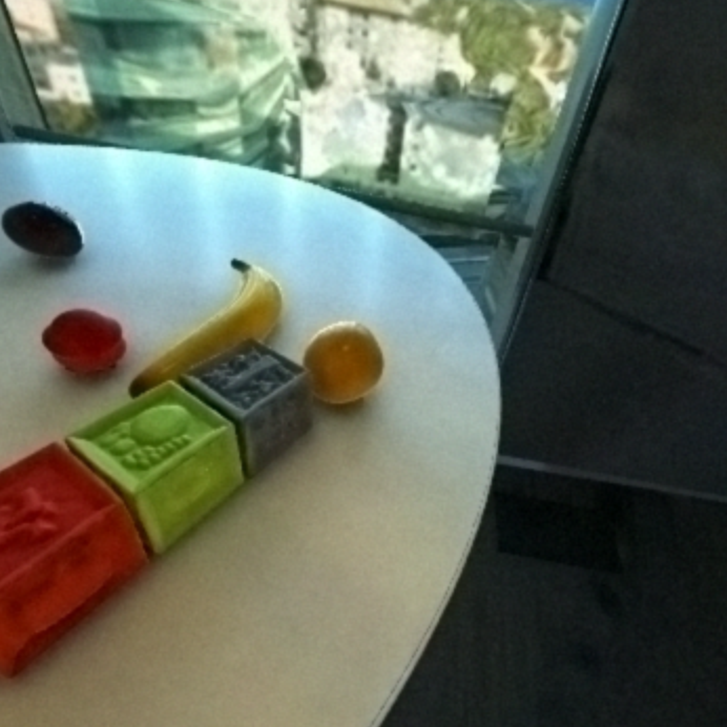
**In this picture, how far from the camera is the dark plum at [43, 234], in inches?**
about 16.3 inches

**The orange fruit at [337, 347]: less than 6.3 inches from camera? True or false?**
false

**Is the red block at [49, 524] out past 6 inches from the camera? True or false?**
true

